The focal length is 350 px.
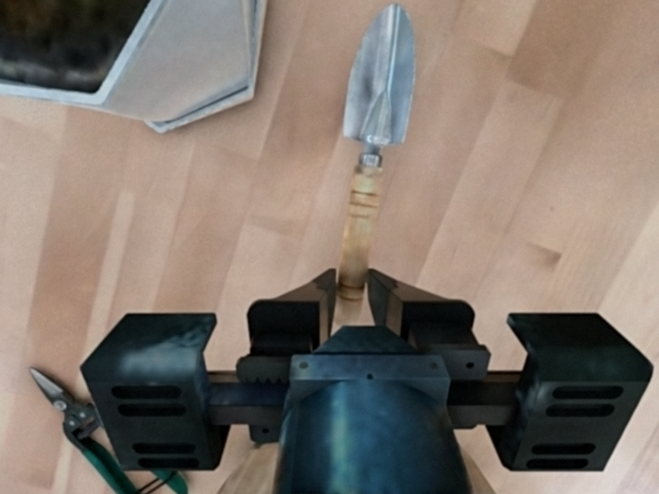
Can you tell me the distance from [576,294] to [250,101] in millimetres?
283

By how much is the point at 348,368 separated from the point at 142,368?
0.065m

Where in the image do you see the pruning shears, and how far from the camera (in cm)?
[71,421], 29.8 cm

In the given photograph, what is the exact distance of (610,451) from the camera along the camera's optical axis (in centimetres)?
12.5

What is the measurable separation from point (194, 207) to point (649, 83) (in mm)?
331

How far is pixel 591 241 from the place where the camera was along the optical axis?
259mm

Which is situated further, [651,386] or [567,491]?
[567,491]

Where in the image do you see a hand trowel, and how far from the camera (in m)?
[370,106], 0.193 m

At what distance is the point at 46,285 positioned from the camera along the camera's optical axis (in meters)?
0.279

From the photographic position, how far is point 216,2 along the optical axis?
132 mm

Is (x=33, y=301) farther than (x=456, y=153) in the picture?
Yes

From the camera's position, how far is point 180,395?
0.379 feet

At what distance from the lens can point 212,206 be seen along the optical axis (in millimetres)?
260

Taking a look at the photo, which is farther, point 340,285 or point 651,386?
point 651,386

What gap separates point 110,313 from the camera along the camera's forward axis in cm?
28.3

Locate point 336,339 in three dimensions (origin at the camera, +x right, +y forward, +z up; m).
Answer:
(0.002, 0.118, -0.031)

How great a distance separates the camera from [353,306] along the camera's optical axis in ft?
0.670

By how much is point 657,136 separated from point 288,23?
0.268 meters

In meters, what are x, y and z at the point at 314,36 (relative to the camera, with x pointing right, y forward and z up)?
(-0.010, 0.231, 0.142)
